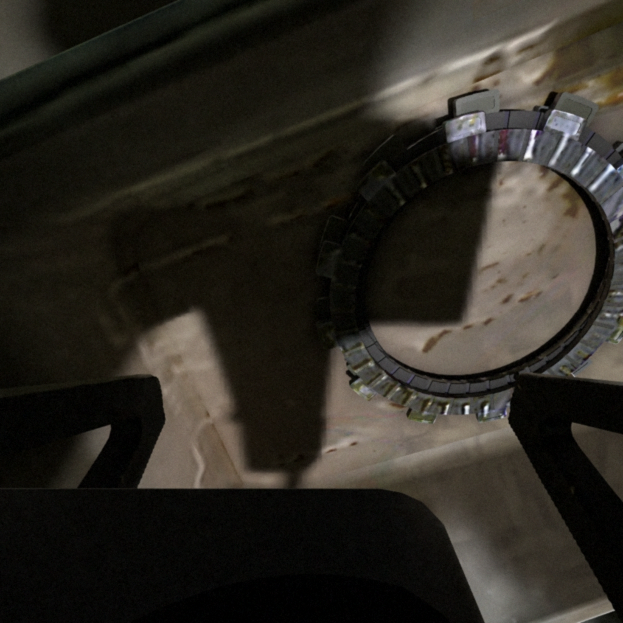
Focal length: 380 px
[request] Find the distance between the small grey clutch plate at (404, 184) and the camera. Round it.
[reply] 12cm
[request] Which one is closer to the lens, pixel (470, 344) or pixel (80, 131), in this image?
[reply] Pixel (80, 131)
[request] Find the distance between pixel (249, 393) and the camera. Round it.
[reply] 17cm
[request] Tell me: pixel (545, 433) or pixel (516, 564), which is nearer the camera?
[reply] Pixel (545, 433)
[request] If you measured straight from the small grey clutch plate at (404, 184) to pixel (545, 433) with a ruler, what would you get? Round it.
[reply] 8cm
